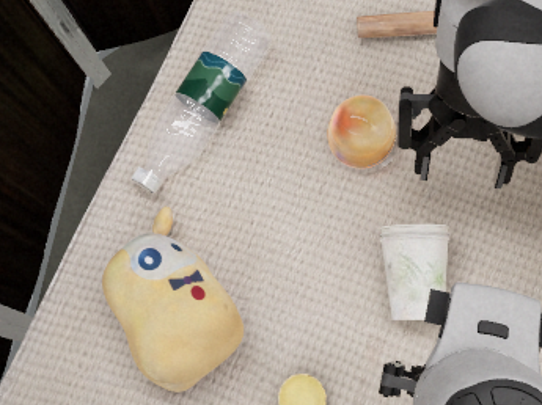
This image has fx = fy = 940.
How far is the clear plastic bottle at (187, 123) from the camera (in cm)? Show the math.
True size ~ 22.0 cm
Opposite edges: (146, 186), (256, 19)
Size in the image = sqrt((256 - 146)**2 + (186 - 19)**2) = 200 px
Distance = focal length * true size / size in the image = 940 * 22.0 / 200 = 103.4 cm
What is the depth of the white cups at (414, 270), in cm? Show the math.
True size ~ 8.3 cm
Opposite edges: (414, 235), (414, 319)
Size in the image = 319 - 235 = 84 px
Distance = focal length * true size / size in the image = 940 * 8.3 / 84 = 92.9 cm
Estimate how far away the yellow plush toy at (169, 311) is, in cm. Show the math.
True size ~ 15.2 cm
Opposite edges: (124, 245), (210, 370)
Size in the image = sqrt((210 - 124)**2 + (370 - 245)**2) = 152 px
Distance = focal length * true size / size in the image = 940 * 15.2 / 152 = 94.0 cm
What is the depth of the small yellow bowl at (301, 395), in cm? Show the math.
True size ~ 4.7 cm
Opposite edges: (278, 395), (324, 395)
Size in the image = 324 - 278 = 46 px
Distance = focal length * true size / size in the image = 940 * 4.7 / 46 = 96.0 cm
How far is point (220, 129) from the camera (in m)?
1.067
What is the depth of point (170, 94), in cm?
108.8
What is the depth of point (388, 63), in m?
1.067
